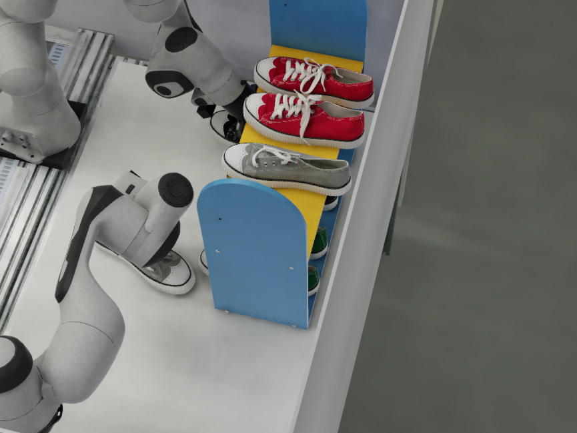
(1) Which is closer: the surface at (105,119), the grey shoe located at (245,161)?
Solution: That would be the grey shoe located at (245,161).
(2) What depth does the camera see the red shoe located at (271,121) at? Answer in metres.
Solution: I'd estimate 2.3 metres.
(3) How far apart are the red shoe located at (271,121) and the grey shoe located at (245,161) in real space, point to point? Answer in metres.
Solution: About 0.1 metres.
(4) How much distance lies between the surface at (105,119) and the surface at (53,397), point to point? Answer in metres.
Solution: Straight line: 1.0 metres.
